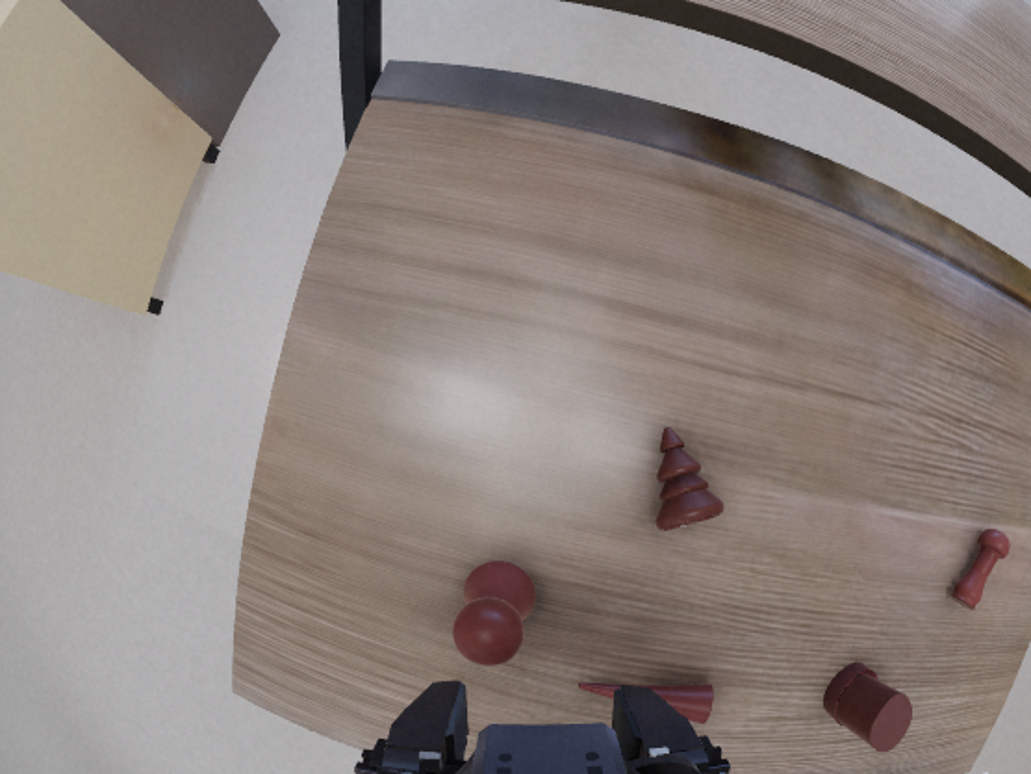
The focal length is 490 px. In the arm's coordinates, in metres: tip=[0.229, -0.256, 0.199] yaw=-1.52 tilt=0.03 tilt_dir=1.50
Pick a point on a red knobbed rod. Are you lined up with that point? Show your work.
Red knobbed rod: pixel (989, 546)
Going straight down, the gripper lands at: (543, 606)
Gap right in the picture ≈ 0.309 m
Gap up in the picture ≈ 0.003 m
Picture right, in the arm's axes = (cos(yaw), sin(yaw)) = (cos(-1.52), sin(-1.52)) = (0.051, -0.999)
Picture up, in the arm's axes = (-sin(yaw), cos(yaw)) = (0.999, 0.051)
Move = gap right · picture right + gap up · picture up = 0.309 · (0.051, -0.999) + 0.003 · (0.999, 0.051) = (0.019, -0.309) m
Target = tip + move = (0.229, -0.256) + (0.019, -0.309) = (0.248, -0.565) m
Distance to move = √(0.019² + (-0.309)²) = 0.310 m
Lined up (within 0.02 m)? 0.310 ≥ 0.02, so no
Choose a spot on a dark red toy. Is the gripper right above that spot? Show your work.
Dark red toy: pixel (688, 489)
Going straight down, the gripper lands at: (543, 606)
Gap right in the picture ≈ 0.070 m
Gap up in the picture ≈ 0.068 m
Picture right, in the arm's axes = (cos(yaw), sin(yaw)) = (cos(-1.52), sin(-1.52)) = (0.051, -0.999)
Picture up, in the arm's axes = (-sin(yaw), cos(yaw)) = (0.999, 0.051)
Move = gap right · picture right + gap up · picture up = 0.070 · (0.051, -0.999) + 0.068 · (0.999, 0.051) = (0.072, -0.066) m
Target = tip + move = (0.229, -0.256) + (0.072, -0.066) = (0.301, -0.322) m
Distance to move = √(0.072² + (-0.066)²) = 0.098 m
Lined up (within 0.02 m)? 0.098 ≥ 0.02, so no
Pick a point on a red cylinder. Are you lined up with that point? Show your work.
Red cylinder: pixel (885, 713)
Going straight down, the gripper lands at: (543, 606)
Gap right in the picture ≈ 0.193 m
Gap up in the picture ≈ -0.071 m
Picture right, in the arm's axes = (cos(yaw), sin(yaw)) = (cos(-1.52), sin(-1.52)) = (0.051, -0.999)
Picture up, in the arm's axes = (-sin(yaw), cos(yaw)) = (0.999, 0.051)
Move = gap right · picture right + gap up · picture up = 0.193 · (0.051, -0.999) + (-0.071) · (0.999, 0.051) = (-0.061, -0.196) m
Target = tip + move = (0.229, -0.256) + (-0.061, -0.196) = (0.168, -0.452) m
Distance to move = √((-0.061)² + (-0.196)²) = 0.205 m
Lined up (within 0.02 m)? 0.205 ≥ 0.02, so no
